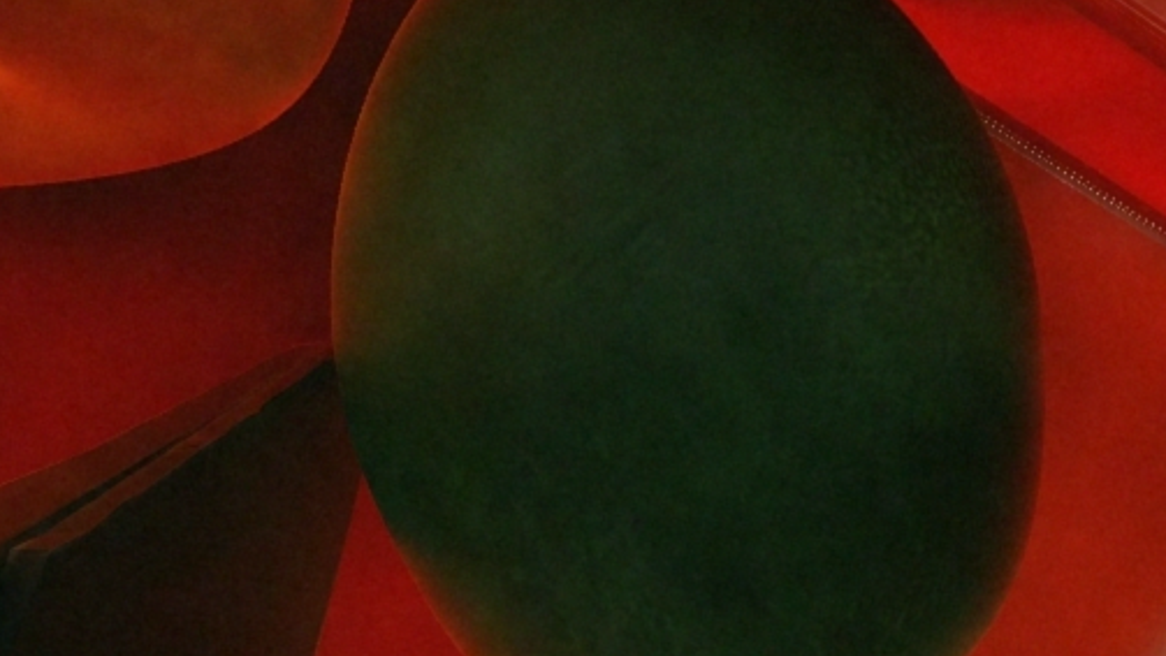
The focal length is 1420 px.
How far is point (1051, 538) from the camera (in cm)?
19.1
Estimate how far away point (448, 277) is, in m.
0.11
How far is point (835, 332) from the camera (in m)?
0.11
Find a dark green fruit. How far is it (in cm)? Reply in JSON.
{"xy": [766, 232], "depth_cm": 10.7}
